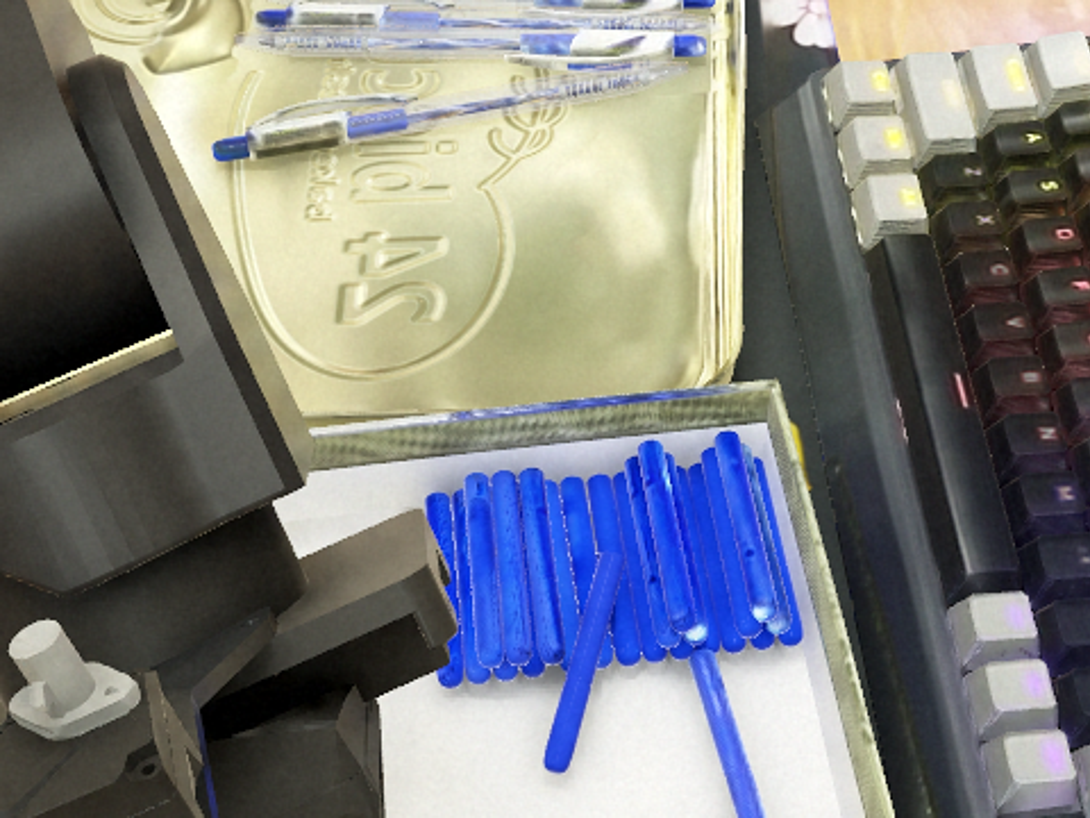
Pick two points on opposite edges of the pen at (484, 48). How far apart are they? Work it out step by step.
True span ≈ 13.2 cm
Edges: (234, 44), (674, 52)
Span in pixels = sqrt((674 - 234)^2 + (52 - 44)^2) = 440 px
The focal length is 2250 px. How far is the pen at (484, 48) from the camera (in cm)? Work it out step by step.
Depth = focal length * true span / span in pixels = 2250 * 13.2 / 440 = 67.5 cm
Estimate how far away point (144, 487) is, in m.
0.37
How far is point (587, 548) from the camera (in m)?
0.55
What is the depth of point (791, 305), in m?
0.62
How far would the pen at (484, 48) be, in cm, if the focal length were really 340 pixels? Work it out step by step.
Depth = focal length * true span / span in pixels = 340 * 13.2 / 440 = 10.2 cm
